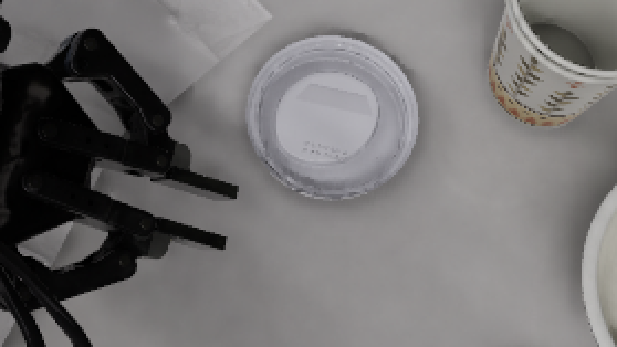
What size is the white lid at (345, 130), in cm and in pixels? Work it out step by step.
True span ≈ 9.7 cm
Endpoints: (272, 57), (391, 176)
Span in pixels = √((391 − 272)² + (176 − 57)²) = 168 px
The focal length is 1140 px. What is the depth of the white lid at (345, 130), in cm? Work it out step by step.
Distance from the camera = focal length × true span ÷ span in pixels = 1140 × 9.7 ÷ 168 = 65.8 cm
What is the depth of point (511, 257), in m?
0.642
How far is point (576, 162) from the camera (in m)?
0.666
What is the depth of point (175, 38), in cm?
66.9
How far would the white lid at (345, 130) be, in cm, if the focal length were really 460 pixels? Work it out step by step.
Distance from the camera = focal length × true span ÷ span in pixels = 460 × 9.7 ÷ 168 = 26.6 cm
